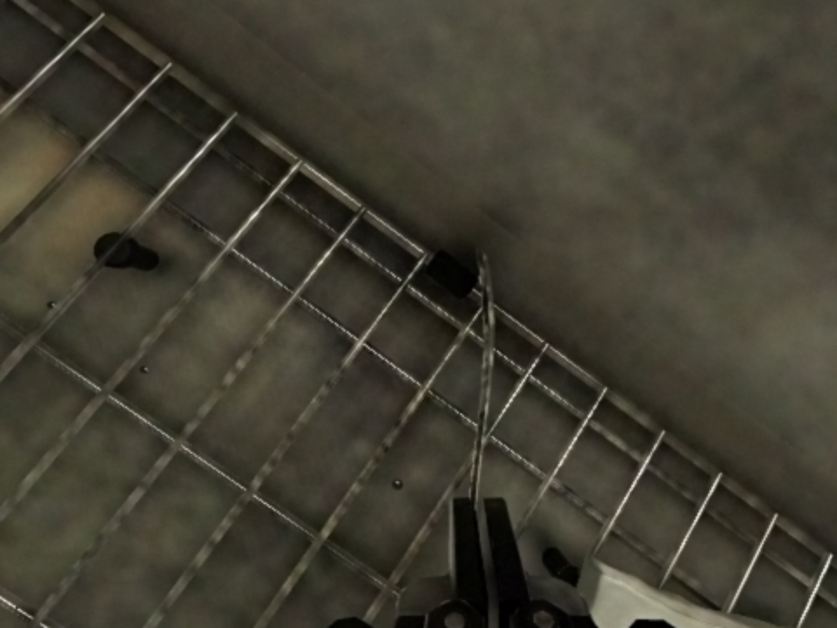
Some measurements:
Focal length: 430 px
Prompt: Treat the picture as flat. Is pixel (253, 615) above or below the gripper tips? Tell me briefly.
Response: In the picture, pixel (253, 615) is below the gripper tips.

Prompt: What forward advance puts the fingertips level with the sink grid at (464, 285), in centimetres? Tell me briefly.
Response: Something like 3.1 cm.

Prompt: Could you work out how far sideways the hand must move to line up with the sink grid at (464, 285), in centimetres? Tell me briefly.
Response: Probably 0.2 cm to the left.

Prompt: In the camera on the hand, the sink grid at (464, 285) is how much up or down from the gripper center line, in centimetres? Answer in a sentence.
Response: It's 6.8 cm up.

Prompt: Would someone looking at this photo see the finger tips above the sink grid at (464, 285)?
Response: No.

